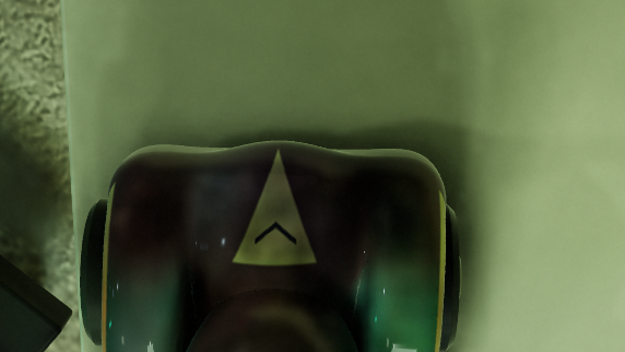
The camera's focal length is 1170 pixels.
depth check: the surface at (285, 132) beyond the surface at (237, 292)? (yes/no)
yes

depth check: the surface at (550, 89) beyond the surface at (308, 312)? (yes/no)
yes

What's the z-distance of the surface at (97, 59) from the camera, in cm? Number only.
20.3

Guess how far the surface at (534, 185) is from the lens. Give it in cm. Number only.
20.6

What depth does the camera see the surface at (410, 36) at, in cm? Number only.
20.0

